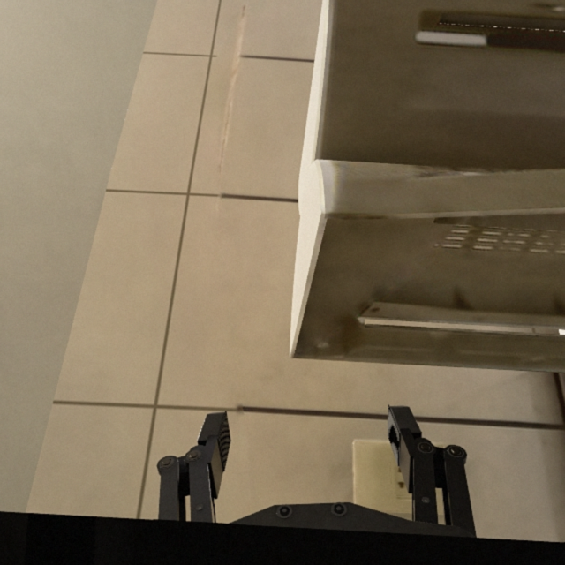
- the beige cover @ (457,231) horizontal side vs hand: right
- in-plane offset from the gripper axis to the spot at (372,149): right 1.4 inches, up 4.5 inches
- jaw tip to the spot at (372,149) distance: 5.6 inches
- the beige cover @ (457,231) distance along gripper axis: 4.4 inches
